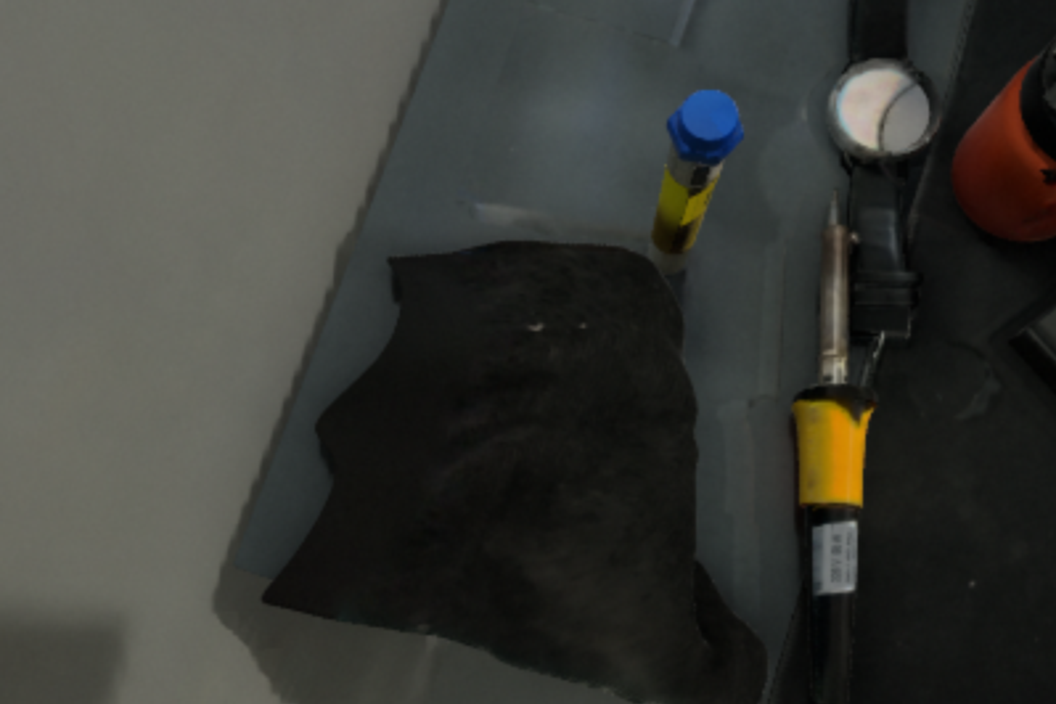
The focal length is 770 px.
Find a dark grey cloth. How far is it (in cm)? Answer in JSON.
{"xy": [528, 363], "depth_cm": 28.9}
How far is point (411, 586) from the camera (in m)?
0.286
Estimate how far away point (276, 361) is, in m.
0.320
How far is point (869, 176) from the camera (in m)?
0.338
